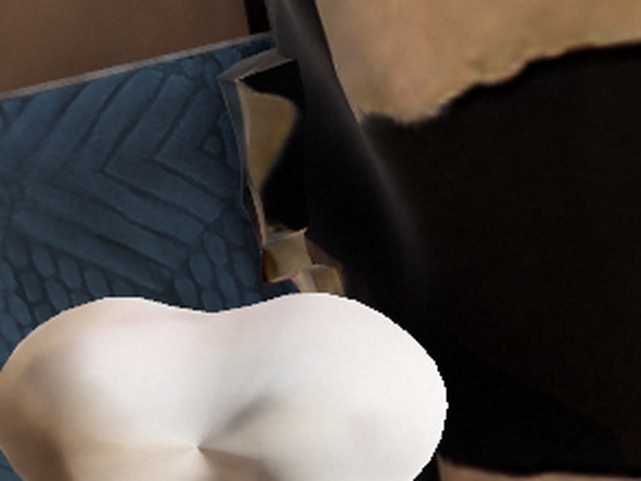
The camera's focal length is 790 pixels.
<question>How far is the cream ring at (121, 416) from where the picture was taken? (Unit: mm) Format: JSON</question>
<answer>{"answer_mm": 49}</answer>
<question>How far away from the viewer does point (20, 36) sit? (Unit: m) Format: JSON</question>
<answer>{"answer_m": 0.683}</answer>
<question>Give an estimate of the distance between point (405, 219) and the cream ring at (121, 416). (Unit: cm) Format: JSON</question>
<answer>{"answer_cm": 15.5}</answer>
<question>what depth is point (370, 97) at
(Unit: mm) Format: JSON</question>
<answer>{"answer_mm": 174}</answer>
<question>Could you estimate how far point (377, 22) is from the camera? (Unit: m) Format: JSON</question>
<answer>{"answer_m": 0.163}</answer>
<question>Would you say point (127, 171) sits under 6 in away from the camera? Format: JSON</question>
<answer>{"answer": false}</answer>
